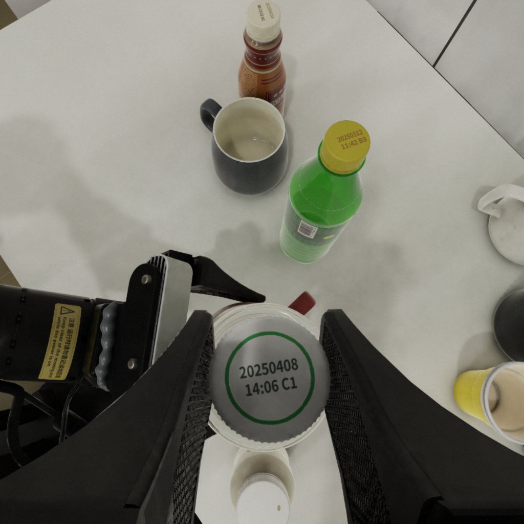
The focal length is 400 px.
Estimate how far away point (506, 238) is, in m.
0.465
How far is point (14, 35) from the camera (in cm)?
55.2
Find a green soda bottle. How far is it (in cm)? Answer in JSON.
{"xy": [324, 191], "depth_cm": 29.4}
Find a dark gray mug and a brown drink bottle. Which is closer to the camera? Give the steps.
Dark gray mug: pixel (254, 152), depth ≈ 51.2 cm
Brown drink bottle: pixel (263, 68), depth ≈ 41.3 cm
Depths: 41.3 < 51.2
Closer to the camera: brown drink bottle
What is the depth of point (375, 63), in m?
0.550
